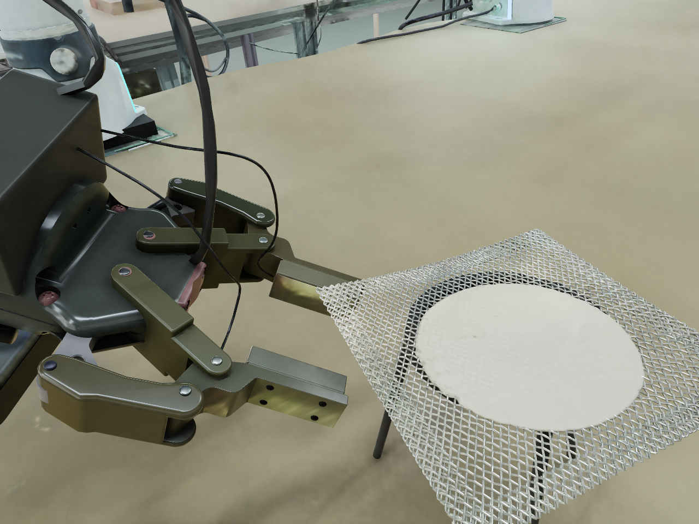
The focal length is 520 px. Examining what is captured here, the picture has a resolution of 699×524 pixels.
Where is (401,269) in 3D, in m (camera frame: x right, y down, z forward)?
(0.047, 0.007, 0.472)

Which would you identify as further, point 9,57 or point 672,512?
point 9,57

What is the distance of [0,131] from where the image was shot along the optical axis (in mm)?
195

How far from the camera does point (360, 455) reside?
0.319 meters

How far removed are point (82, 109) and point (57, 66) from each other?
1.806ft

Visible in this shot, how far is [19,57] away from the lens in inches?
26.16

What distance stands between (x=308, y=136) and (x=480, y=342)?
59.8 cm

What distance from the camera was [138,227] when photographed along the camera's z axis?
0.255m

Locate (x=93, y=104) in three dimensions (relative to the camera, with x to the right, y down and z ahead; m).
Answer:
(-0.109, -0.067, 0.222)

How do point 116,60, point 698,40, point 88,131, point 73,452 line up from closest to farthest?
point 88,131, point 73,452, point 698,40, point 116,60

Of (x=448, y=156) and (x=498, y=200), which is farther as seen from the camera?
(x=448, y=156)

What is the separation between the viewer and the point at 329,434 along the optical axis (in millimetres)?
333

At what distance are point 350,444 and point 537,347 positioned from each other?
166mm

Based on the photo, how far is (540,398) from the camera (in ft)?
0.588

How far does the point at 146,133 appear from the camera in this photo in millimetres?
777

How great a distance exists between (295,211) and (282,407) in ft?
1.193

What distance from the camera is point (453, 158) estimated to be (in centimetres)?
65.8
